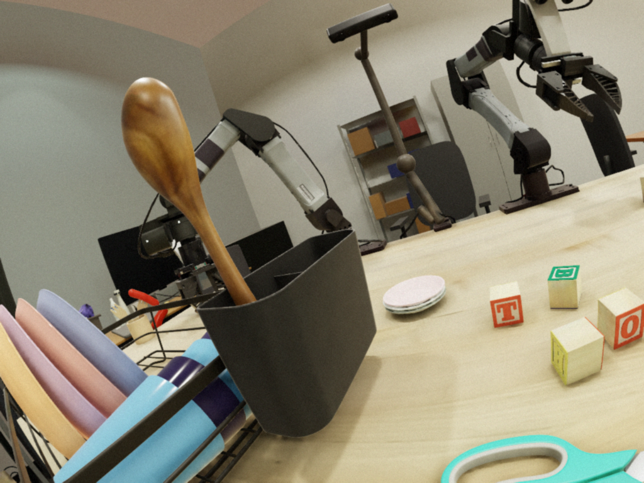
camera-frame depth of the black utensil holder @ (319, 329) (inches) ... 6.8
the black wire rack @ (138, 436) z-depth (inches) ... 4.2
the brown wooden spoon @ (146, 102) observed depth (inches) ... 6.1
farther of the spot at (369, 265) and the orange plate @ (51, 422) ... spot at (369, 265)
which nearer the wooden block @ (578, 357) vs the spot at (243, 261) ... wooden block @ (578, 357)
